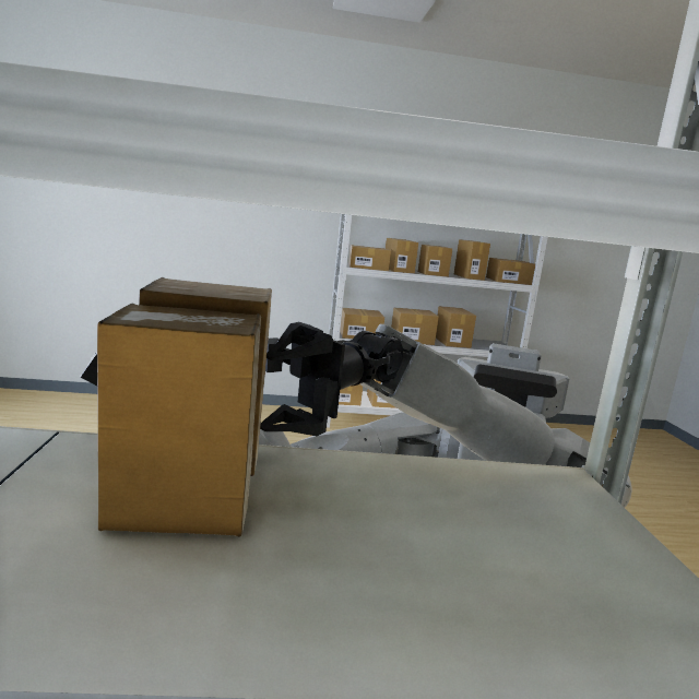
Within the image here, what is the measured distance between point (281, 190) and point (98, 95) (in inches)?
3.70

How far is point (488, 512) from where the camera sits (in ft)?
2.037

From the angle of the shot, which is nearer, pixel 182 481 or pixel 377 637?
pixel 377 637

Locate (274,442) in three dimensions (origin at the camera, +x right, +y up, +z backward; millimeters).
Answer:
(-151, -188, -1118)

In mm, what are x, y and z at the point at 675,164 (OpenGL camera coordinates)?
(168, 96, -286)

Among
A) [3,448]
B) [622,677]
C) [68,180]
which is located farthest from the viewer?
[3,448]

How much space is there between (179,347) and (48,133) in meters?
0.233

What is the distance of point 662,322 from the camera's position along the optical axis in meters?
0.696

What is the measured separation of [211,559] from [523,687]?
0.268 meters

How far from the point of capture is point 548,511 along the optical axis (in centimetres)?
63.8

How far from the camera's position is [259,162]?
0.894 ft

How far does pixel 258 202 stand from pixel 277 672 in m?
0.309

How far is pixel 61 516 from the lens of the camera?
1.727ft

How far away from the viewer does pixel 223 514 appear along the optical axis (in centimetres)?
51.6

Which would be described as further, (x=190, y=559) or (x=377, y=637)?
(x=190, y=559)

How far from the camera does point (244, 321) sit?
527 mm

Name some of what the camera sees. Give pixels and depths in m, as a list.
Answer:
- brown cardboard parcel (188, 482): 0.504 m

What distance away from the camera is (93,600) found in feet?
1.391
